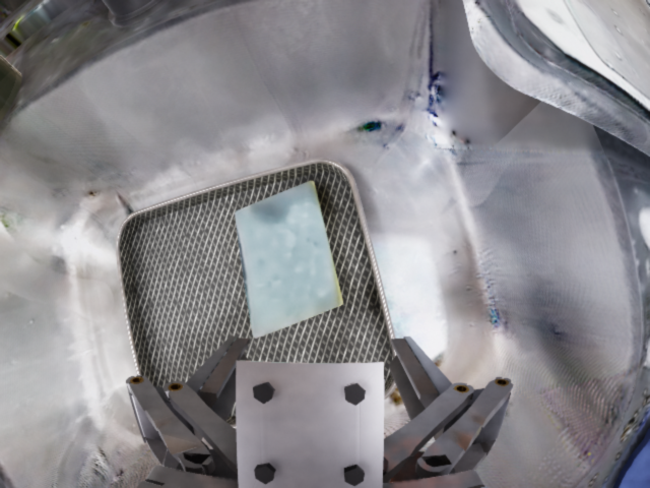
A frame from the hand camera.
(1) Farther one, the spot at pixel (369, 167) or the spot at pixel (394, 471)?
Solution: The spot at pixel (369, 167)
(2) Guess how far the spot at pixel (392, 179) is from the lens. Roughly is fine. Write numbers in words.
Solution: Thirty centimetres
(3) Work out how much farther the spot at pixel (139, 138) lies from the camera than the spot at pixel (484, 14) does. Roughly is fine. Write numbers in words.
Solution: Sixteen centimetres
